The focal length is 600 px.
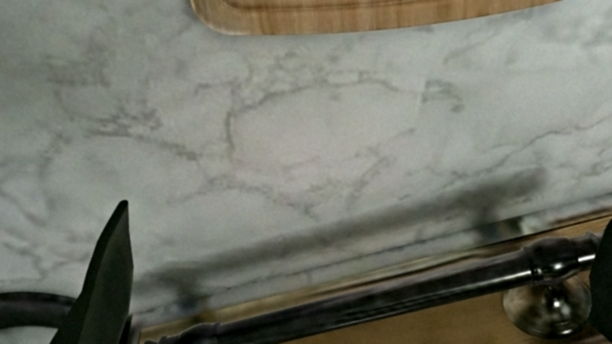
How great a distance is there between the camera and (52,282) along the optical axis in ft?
1.555

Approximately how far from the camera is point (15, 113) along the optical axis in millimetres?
379

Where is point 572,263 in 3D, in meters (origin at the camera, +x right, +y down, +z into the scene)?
(0.157, 0.054, 0.354)

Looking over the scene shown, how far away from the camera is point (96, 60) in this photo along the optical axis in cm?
36.0

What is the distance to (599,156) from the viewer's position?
16.78 inches

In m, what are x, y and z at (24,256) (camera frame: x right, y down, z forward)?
(-0.213, 0.064, 0.455)

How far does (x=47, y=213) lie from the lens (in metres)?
0.431

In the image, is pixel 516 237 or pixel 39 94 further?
pixel 516 237

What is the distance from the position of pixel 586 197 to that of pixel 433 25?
19.4cm

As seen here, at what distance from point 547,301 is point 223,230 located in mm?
228

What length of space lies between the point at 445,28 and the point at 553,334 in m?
0.199

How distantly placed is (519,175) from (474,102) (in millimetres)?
76

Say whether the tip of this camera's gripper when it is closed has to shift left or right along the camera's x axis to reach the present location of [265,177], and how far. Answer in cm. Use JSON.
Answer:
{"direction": "left", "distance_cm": 3.9}

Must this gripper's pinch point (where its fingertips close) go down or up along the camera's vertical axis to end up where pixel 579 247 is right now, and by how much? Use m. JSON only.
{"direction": "down", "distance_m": 0.036}

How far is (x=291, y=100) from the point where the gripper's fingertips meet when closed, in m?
0.270

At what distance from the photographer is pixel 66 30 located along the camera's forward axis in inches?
13.66

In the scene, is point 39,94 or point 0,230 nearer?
point 39,94

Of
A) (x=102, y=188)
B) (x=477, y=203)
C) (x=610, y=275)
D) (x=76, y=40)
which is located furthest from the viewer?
(x=477, y=203)

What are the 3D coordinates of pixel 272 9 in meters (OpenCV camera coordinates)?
(-0.018, -0.087, 0.324)

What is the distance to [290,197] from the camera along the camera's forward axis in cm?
43.3

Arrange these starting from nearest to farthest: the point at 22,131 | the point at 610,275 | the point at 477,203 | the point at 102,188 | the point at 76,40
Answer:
the point at 610,275 < the point at 76,40 < the point at 22,131 < the point at 102,188 < the point at 477,203

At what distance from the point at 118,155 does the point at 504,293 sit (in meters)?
0.275

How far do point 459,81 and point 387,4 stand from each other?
0.277 feet

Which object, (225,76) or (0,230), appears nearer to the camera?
(225,76)

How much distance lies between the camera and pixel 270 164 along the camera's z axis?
414 mm

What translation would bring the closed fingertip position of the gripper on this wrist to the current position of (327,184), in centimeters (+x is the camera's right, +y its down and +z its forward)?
(0.5, 0.0, 30.8)

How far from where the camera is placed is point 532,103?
0.396 m
